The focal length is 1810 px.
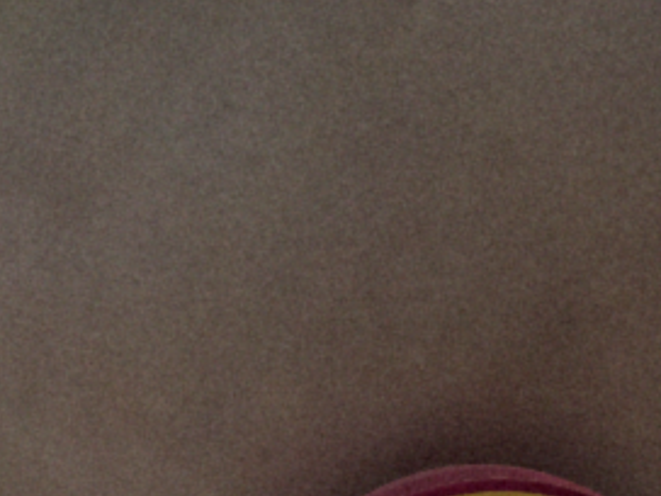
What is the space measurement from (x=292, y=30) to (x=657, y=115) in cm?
5.0

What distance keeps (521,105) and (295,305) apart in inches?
1.57

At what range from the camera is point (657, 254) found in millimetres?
249

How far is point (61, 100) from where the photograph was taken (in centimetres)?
23.9

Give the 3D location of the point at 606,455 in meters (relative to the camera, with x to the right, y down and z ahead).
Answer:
(0.038, 0.029, 0.252)

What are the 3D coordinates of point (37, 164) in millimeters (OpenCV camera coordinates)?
(-39, -11, 239)

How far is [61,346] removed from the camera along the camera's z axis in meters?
0.243

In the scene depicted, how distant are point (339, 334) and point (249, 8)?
4.5 cm

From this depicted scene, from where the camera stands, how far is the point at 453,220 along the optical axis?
9.66 inches

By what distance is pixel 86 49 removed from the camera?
238 mm

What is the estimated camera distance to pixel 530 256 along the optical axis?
0.811ft

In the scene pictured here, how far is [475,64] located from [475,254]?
0.99 inches

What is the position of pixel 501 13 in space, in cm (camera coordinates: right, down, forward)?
(2.2, -3.1, 24.2)

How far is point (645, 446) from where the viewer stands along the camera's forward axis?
0.252 meters

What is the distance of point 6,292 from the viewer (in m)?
0.241

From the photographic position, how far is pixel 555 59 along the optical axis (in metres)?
0.244
